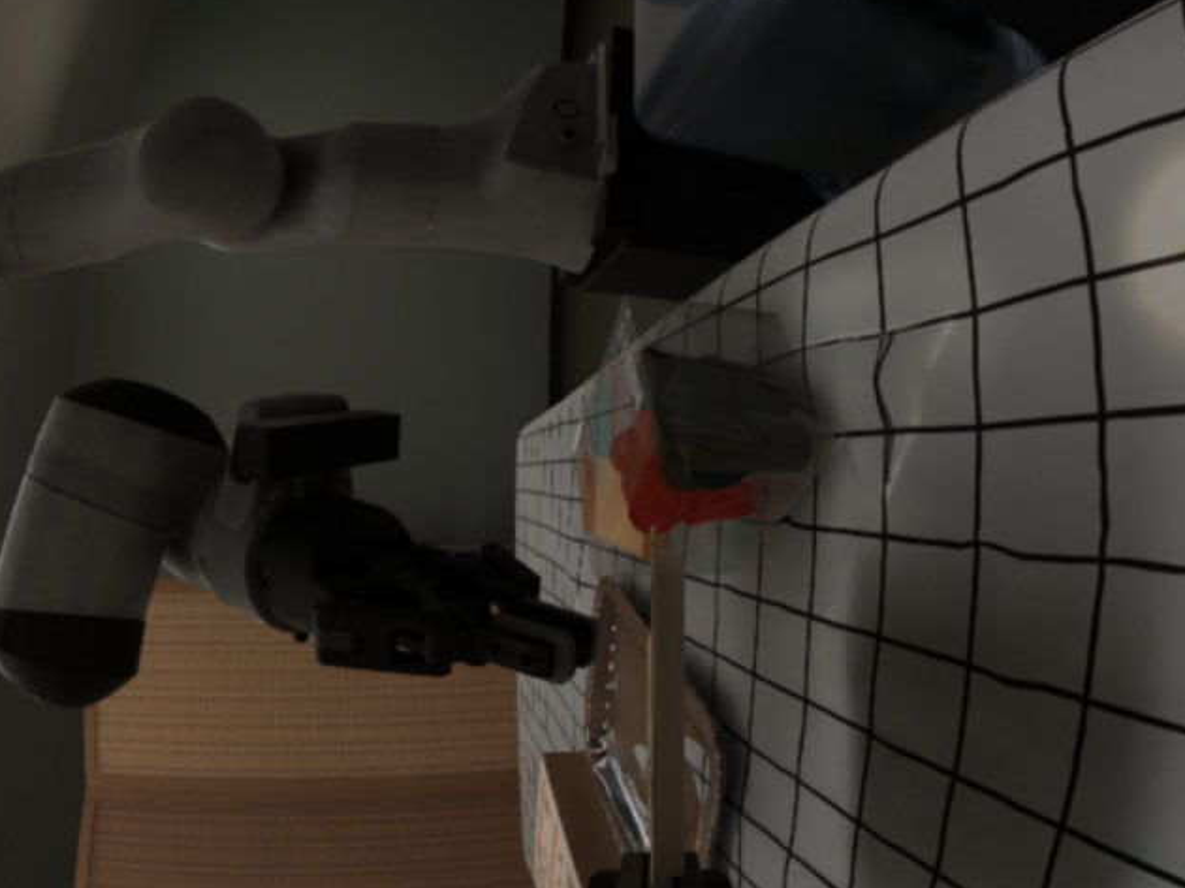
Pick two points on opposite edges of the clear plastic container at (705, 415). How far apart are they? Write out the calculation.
True size ≈ 12.9 cm
Edges: (705, 303), (705, 573)
Size in the image = 573 - 303 = 270 px
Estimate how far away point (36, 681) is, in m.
0.25
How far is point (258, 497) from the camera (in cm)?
31.3
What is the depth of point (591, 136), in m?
0.53
